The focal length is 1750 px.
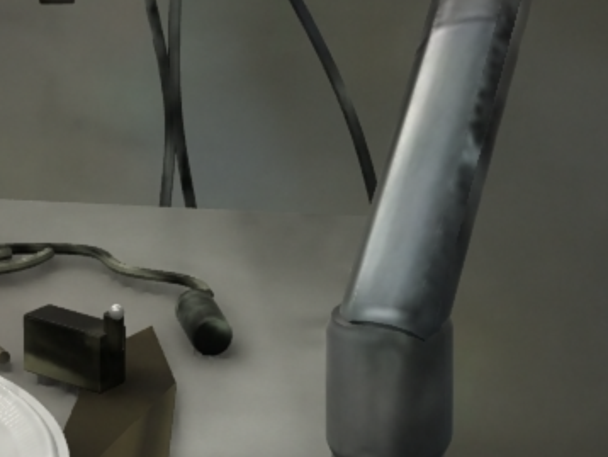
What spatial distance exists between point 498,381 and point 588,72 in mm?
283

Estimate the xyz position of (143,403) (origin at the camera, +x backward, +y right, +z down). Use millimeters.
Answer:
(-659, -61, 66)

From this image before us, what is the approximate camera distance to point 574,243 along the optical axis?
149.7cm

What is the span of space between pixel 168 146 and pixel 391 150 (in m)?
0.404

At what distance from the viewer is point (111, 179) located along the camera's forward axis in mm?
1489

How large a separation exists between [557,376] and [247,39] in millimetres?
401

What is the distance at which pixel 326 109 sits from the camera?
1.466 m

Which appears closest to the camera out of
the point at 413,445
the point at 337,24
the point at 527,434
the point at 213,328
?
the point at 413,445

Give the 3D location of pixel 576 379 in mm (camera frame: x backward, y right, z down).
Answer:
(-1534, 238, 132)

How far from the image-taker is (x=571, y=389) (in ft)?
5.043

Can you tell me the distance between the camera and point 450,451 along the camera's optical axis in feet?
5.109

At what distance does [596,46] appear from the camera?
4.744 feet

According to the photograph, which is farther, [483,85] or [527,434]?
[527,434]

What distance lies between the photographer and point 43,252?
81.0 cm

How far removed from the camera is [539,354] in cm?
152.8

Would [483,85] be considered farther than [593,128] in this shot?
No

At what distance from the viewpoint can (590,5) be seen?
4.711 feet

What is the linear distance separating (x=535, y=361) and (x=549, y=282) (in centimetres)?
7.3

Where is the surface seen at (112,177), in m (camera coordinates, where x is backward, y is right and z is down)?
(-1.488, -0.163, -0.043)

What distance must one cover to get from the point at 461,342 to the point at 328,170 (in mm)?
193

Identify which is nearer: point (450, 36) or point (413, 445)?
point (413, 445)

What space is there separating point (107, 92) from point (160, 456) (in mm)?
880

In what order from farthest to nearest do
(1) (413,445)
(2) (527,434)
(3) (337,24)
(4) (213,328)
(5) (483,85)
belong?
(2) (527,434)
(3) (337,24)
(4) (213,328)
(5) (483,85)
(1) (413,445)
